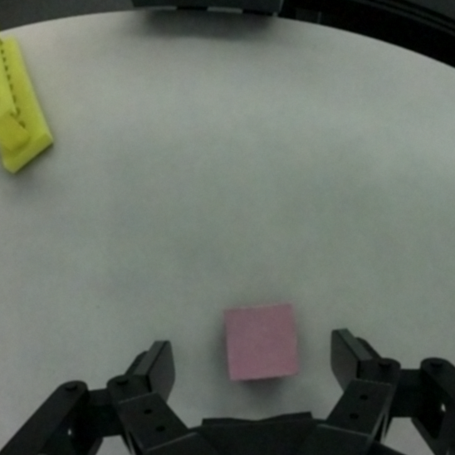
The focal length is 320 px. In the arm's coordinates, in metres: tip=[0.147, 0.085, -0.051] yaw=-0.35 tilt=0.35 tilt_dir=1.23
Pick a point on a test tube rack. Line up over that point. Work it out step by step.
Test tube rack: pixel (26, 124)
Where the gripper would land: (252, 348)
Gap right in the image ≈ -0.171 m
Gap up in the image ≈ 0.176 m
Image right, in the arm's axes = (cos(yaw), sin(yaw)) = (cos(-0.35), sin(-0.35)) = (0.939, -0.343)
Image up, in the arm's axes = (-sin(yaw), cos(yaw)) = (0.343, 0.939)
Move = gap right × image right + gap up × image up = -0.171 × (0.939, -0.343) + 0.176 × (0.343, 0.939) = (-0.100, 0.224) m
New position = tip + move = (0.147, 0.085) + (-0.100, 0.224) = (0.047, 0.309) m
Length of the move = √((-0.100)² + 0.224²) = 0.245 m
Already lined up (within 0.02 m)? 0.245 ≥ 0.02, so no
